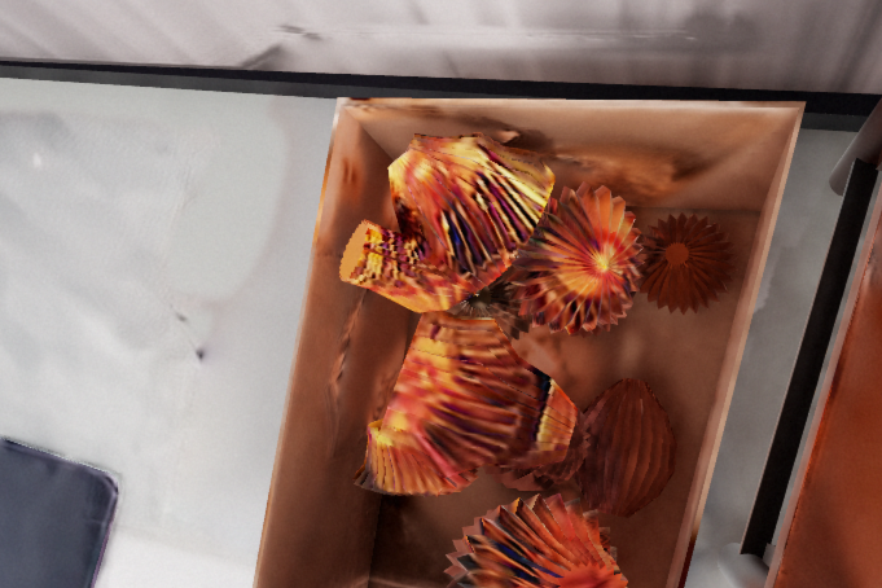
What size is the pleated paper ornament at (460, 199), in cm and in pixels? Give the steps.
Actual size ≈ 14.7 cm
Opposite edges: (403, 305), (493, 139)
Size in the image = sqrt((493 - 403)^2 + (305 - 139)^2) = 189 px
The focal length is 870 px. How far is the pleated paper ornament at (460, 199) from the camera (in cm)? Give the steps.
Depth = focal length * actual size / size in the image = 870 * 14.7 / 189 = 67.7 cm
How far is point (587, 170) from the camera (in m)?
0.845
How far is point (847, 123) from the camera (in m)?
0.892
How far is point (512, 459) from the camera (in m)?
0.700
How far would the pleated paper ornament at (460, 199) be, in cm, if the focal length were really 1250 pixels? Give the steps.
Depth = focal length * actual size / size in the image = 1250 * 14.7 / 189 = 97.2 cm
